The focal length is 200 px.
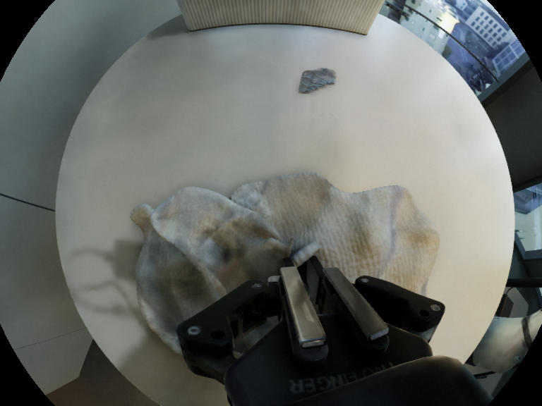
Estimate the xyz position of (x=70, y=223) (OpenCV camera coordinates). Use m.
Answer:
(-0.289, 0.030, 0.194)

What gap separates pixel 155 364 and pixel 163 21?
2.913ft

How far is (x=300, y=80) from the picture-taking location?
0.244 metres

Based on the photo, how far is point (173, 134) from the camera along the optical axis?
0.222 metres

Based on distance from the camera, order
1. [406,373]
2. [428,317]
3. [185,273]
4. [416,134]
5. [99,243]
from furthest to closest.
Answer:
[416,134] > [99,243] > [185,273] > [428,317] > [406,373]

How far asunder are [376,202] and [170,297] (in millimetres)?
203

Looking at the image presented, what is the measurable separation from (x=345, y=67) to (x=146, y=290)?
38.5 centimetres

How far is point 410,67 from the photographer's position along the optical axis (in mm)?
269

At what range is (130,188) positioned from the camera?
0.206 metres

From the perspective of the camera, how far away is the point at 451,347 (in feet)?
0.527

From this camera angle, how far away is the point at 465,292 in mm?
179

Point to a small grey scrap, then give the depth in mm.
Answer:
(307, 81), 240 mm

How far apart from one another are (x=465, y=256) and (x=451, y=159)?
0.486 ft

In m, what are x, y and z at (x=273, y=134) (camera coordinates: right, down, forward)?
(0.003, -0.078, 0.223)

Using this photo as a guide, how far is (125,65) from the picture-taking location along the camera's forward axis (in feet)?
0.858

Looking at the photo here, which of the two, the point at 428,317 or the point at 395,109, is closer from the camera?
the point at 428,317

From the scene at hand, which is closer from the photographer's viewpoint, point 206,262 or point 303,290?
point 303,290

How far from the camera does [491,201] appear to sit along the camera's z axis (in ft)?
0.693
